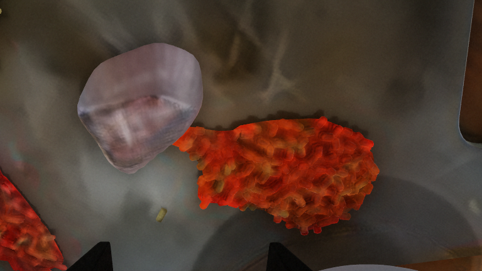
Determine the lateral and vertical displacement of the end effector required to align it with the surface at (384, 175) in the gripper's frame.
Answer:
9.3 centimetres to the right / 1.9 centimetres down.
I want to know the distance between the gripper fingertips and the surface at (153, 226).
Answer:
9.3 centimetres.
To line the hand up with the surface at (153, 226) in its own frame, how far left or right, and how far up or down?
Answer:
1.9 centimetres to the left / 4.9 centimetres down.
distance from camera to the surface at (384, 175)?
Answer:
19.1 centimetres.
